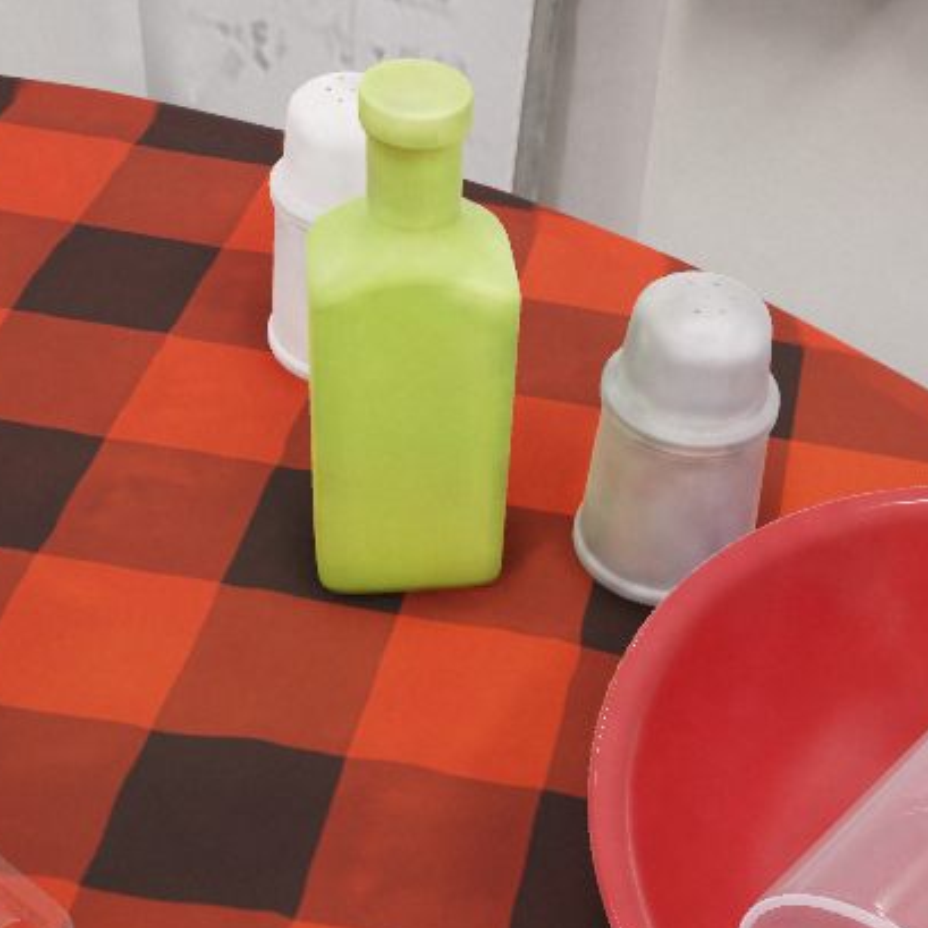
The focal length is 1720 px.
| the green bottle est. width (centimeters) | 4.0 |
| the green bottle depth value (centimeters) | 33.9 |
